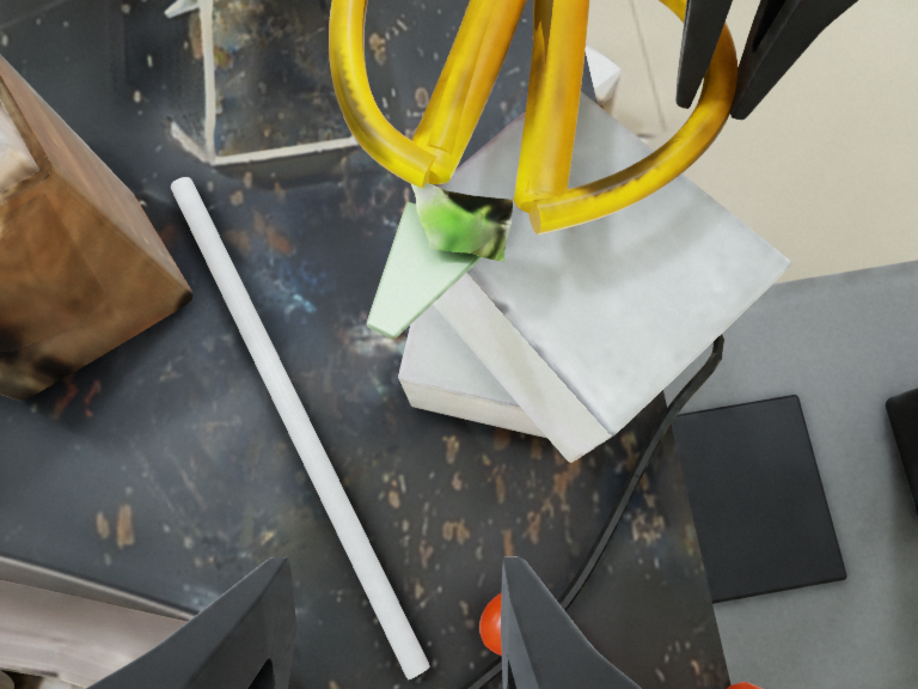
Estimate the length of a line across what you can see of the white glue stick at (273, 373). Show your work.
Physical size ~ 23.9 cm
Edge pixels: (179, 178), (419, 674)
Size in pixels = sqrt((419 - 179)**2 + (674 - 178)**2) = 551 px
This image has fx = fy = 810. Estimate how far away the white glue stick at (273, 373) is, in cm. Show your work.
Depth = focal length * physical size / size in pixels = 810 * 23.9 / 551 = 35.1 cm
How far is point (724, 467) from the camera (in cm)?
86.9
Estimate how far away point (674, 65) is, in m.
1.202
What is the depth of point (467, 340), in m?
0.285
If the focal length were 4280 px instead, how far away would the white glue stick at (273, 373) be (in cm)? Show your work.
Depth = focal length * physical size / size in pixels = 4280 * 23.9 / 551 = 185.6 cm
